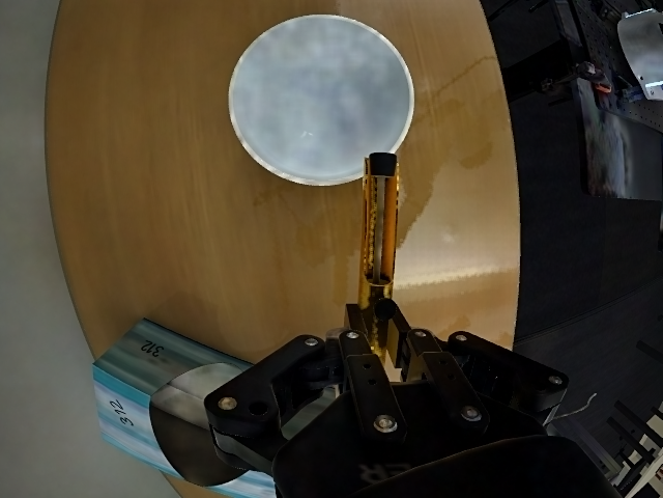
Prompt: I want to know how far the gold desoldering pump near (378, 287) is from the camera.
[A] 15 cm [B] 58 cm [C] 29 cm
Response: [A]

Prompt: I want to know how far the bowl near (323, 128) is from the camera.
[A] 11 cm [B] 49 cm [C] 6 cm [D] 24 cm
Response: [D]

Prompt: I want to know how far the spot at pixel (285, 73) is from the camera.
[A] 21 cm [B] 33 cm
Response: [A]

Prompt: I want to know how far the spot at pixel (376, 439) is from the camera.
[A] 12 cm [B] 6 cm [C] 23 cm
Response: [B]

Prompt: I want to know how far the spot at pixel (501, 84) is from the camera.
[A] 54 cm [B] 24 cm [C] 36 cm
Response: [B]

